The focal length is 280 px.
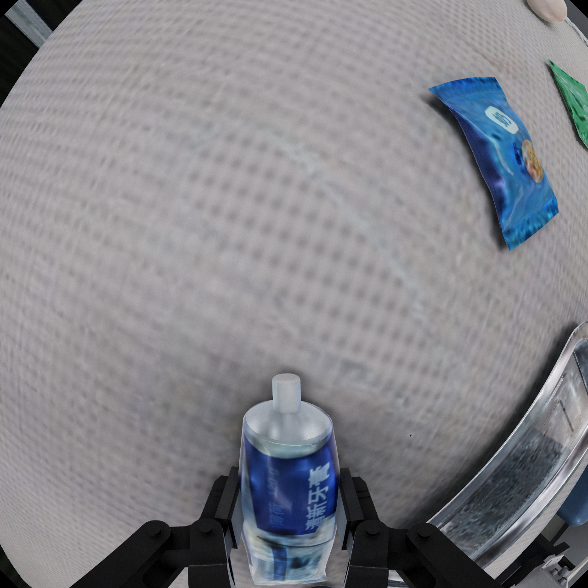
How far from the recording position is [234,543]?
79 mm

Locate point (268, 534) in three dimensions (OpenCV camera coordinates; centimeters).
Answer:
(-1.1, 11.0, 9.3)

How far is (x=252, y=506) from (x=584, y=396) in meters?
0.289

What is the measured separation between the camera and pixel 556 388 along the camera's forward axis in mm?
134

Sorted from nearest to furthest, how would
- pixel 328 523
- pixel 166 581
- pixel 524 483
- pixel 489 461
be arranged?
pixel 166 581
pixel 328 523
pixel 489 461
pixel 524 483

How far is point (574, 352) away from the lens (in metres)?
0.133

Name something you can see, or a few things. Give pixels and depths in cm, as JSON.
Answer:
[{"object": "blue small snack bag", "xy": [513, 175], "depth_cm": 10.1}]

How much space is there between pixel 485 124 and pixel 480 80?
47 mm

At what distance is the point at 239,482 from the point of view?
0.323ft

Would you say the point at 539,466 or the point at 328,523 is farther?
the point at 539,466

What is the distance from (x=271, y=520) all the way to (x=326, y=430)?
1.98 inches

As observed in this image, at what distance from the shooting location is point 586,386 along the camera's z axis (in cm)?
13.9

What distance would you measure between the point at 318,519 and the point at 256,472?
3.9 centimetres

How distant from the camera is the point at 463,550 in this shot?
0.466 feet

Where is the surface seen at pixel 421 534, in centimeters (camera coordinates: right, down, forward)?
(4.4, 8.3, 6.3)

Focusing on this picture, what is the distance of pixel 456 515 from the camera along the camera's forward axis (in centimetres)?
13.4

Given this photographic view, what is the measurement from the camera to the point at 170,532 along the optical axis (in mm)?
65

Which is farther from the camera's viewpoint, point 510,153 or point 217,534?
point 510,153
